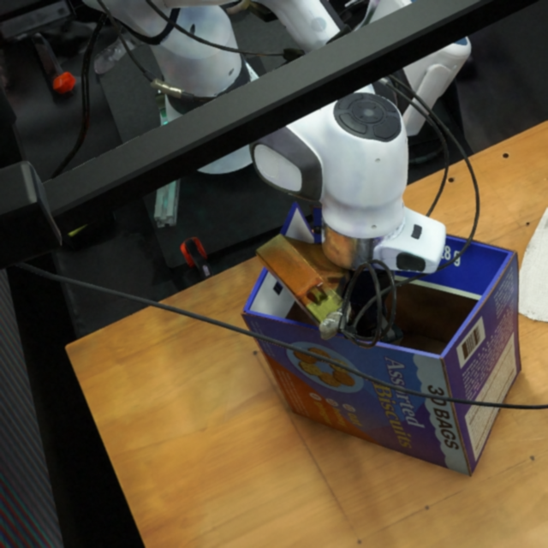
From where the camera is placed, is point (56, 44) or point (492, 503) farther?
point (56, 44)

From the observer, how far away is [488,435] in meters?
1.732

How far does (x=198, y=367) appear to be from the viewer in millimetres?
1883

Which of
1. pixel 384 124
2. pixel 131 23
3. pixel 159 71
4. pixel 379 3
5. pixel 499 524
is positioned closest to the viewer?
pixel 384 124

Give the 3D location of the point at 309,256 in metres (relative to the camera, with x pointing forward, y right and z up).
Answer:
(1.584, 0.038, 0.019)

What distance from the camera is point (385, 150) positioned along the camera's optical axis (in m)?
1.473

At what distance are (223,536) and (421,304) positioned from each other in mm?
361

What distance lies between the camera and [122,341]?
193.3 cm

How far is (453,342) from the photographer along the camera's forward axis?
154.6 cm

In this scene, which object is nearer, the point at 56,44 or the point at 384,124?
the point at 384,124

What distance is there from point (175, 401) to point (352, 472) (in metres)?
0.254

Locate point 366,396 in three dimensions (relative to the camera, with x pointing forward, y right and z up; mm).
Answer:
(1664, 104, -137)

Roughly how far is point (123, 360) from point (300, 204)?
36.5 centimetres

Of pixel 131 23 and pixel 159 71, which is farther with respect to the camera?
pixel 159 71

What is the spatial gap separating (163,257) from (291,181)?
606mm

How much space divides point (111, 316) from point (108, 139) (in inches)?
13.29

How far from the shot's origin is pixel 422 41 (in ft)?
3.136

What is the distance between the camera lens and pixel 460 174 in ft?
6.494

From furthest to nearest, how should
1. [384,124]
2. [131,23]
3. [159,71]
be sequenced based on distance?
[159,71]
[131,23]
[384,124]

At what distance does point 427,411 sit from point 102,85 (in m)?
0.940

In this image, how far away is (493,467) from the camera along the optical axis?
67.38 inches

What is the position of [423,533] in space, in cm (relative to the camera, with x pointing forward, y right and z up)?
(168.2, 17.0, -29.4)

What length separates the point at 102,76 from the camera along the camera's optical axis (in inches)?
92.31
